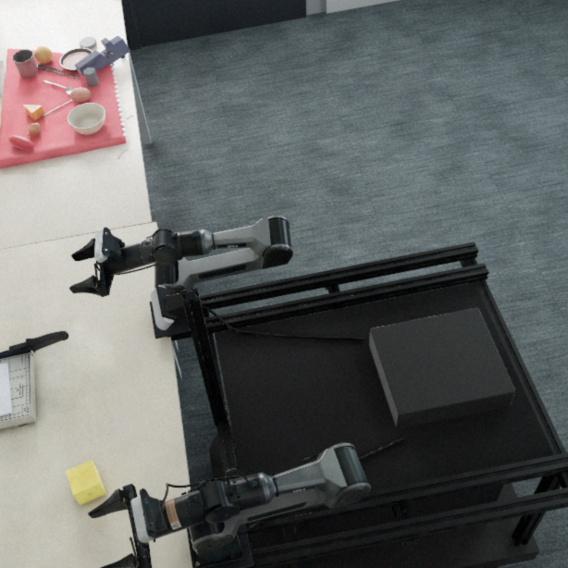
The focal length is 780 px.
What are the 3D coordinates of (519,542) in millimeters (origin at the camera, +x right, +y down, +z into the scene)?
(605, 668, 2077)

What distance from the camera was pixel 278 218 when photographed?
5.791ft

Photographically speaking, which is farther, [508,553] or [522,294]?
[522,294]

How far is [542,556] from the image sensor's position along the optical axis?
91.48 inches

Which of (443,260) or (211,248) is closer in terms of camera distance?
(211,248)

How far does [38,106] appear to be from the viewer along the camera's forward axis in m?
2.41

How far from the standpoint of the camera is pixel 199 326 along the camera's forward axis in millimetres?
1474

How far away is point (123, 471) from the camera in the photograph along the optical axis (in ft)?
5.66

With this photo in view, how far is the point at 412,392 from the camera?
5.716 feet

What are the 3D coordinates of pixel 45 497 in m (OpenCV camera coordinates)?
(-0.526, 0.472, 1.697)

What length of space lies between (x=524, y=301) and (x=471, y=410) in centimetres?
120.2

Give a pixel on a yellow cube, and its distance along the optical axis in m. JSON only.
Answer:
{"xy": [89, 482], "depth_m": 1.651}

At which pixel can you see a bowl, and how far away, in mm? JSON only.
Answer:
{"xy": [92, 121], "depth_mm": 2398}

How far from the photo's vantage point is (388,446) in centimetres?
173.6

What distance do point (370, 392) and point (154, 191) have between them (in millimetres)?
1758

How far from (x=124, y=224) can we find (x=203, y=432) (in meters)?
0.81

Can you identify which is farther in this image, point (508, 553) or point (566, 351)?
point (566, 351)

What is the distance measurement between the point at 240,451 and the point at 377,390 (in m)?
0.35

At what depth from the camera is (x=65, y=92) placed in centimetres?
249.9
